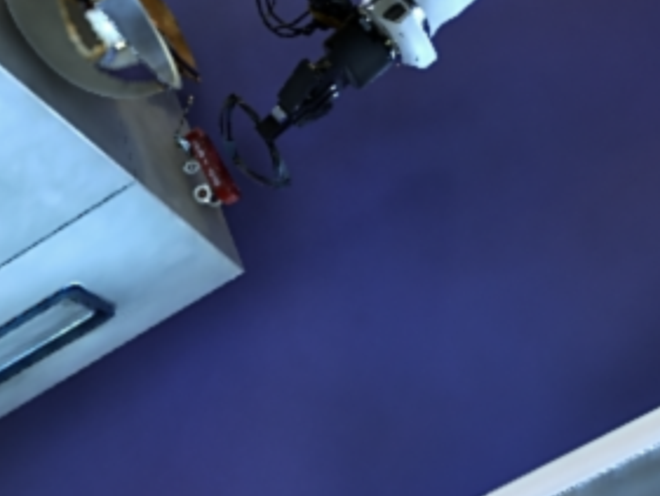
Would you say the spot at pixel (456, 186) or the spot at pixel (207, 43) is farther from the camera? Use a full sentence. Between the spot at pixel (456, 186) and the spot at pixel (207, 43), the object deeper in the scene is the spot at pixel (207, 43).
Work out how far the spot at pixel (355, 165) is from the camera's viewpoint. [mm] Use a full sentence. The distance from the camera to the spot at pixel (355, 165) comes out to 750 millimeters.
Is the distance from the camera to the spot at pixel (311, 69) smaller than the distance from the camera to the spot at pixel (205, 27)? Yep
How far is the red toy wagon @ (198, 139) from where the picture was taken (mm)? Use a full sentence. In this image, the depth of the red toy wagon @ (198, 139) is roughly 663 millimeters.
